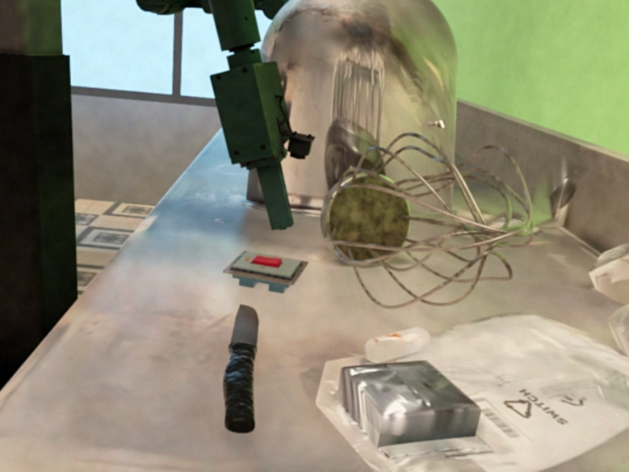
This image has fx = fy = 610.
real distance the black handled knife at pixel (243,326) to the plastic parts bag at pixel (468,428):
23.2cm
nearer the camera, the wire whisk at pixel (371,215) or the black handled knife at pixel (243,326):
the black handled knife
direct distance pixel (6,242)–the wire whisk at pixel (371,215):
65.4cm
